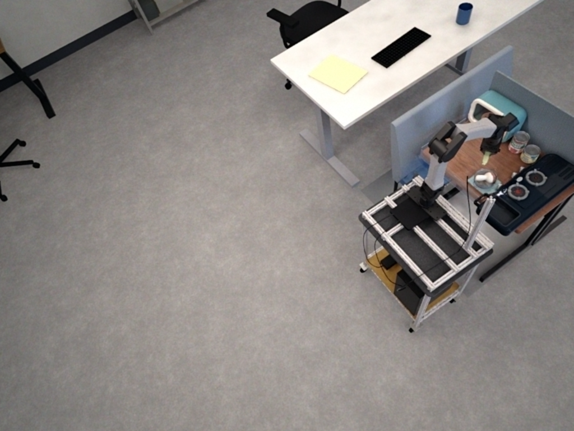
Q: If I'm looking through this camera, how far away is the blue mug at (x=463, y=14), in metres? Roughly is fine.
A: 2.3
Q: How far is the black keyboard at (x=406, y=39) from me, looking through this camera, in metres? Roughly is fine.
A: 2.3
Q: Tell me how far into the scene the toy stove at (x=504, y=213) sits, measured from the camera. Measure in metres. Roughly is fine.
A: 1.7
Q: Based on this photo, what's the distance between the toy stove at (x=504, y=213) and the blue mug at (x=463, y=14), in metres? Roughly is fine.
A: 1.3
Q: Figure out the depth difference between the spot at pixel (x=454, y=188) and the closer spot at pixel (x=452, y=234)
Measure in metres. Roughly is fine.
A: 0.8
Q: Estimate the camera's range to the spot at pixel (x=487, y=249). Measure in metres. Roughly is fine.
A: 1.7
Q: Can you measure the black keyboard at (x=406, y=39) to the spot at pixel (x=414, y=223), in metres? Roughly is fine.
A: 1.2
